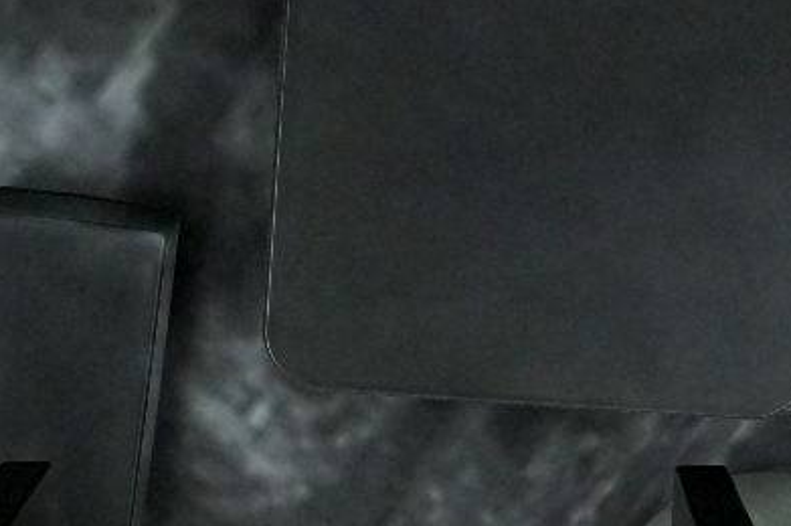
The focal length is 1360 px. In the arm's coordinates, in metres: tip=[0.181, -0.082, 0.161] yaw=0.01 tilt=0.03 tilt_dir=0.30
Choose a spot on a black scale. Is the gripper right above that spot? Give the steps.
Black scale: pixel (733, 148)
Spot straight below the gripper: (369, 313)
Error right in the picture ~ 0.081 m
Error up in the picture ~ 0.037 m
Picture right, in the arm's axes = (cos(yaw), sin(yaw)) = (cos(0.01), sin(0.01)) = (1.000, 0.010)
Picture up, in the arm's axes = (-sin(yaw), cos(yaw)) = (-0.010, 1.000)
Move = error right * picture right + error up * picture up = 0.081 * (1.000, 0.010) + 0.037 * (-0.010, 1.000) = (0.081, 0.038) m
New position = tip + move = (0.181, -0.082) + (0.081, 0.038) = (0.262, -0.044) m
Distance to move = sqrt(0.081**2 + 0.038**2) = 0.089 m
Lined up (within 0.02 m)? 0.089 >= 0.02, so no
